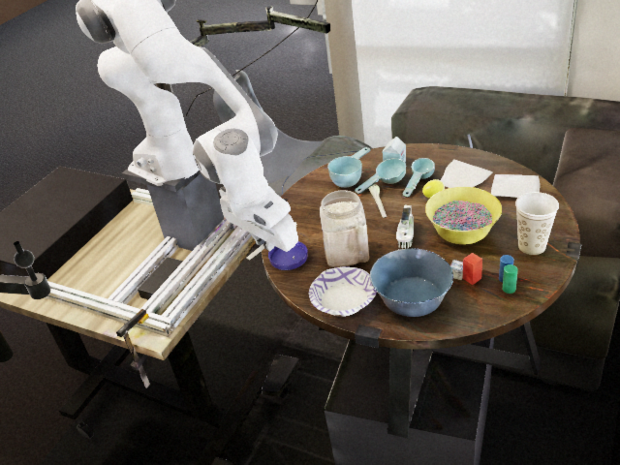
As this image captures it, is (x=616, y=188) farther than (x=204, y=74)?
Yes

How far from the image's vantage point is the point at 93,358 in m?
2.759

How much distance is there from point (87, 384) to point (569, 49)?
235.2 centimetres

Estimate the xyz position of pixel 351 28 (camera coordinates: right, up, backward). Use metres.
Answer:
(0.190, 0.941, -3.064)

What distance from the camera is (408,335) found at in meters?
1.364

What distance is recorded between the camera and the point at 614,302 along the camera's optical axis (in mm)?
2038

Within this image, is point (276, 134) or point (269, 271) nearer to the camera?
point (276, 134)

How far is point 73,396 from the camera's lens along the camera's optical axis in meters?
2.608

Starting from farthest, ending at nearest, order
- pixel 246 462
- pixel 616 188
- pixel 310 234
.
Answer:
pixel 246 462 > pixel 616 188 > pixel 310 234

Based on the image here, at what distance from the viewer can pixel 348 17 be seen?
119.58 inches

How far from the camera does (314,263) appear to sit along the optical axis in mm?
1577

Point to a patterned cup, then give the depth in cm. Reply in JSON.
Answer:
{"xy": [534, 242], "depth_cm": 148.2}

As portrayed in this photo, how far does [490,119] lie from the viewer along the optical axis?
2623 mm

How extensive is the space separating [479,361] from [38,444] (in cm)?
176.1

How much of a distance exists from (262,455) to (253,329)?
640mm

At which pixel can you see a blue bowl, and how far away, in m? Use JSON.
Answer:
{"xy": [418, 274], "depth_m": 1.488}

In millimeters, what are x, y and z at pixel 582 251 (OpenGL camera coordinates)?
(891, -62, -2168)

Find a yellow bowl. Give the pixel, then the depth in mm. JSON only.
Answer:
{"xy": [439, 201], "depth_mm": 1631}

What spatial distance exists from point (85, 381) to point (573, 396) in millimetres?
1886

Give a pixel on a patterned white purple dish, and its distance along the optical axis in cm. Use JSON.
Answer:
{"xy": [332, 284], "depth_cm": 150.0}

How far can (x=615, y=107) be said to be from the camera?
2571 mm
